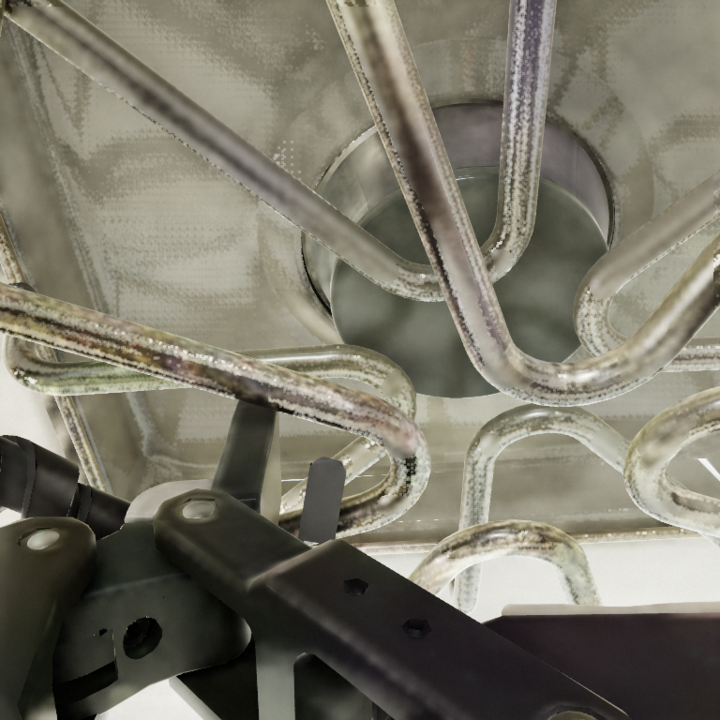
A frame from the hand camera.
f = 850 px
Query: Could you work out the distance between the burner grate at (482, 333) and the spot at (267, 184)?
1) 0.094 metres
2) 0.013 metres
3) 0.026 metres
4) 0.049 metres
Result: 4)
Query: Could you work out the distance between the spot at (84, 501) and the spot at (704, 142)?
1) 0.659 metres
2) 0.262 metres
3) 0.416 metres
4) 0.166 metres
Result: 4)
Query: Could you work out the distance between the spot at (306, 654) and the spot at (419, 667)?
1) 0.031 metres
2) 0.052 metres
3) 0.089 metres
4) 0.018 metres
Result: 4)
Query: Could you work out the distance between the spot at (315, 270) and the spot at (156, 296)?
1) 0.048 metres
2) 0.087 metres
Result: 1)
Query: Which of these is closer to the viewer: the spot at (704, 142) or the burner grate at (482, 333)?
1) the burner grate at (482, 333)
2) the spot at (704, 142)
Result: 1)
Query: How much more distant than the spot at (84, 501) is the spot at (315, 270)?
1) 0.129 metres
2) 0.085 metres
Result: 2)
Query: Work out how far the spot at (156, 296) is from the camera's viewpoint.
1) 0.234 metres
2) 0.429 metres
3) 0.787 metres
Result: 1)
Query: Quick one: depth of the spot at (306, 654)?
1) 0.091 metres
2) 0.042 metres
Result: 1)
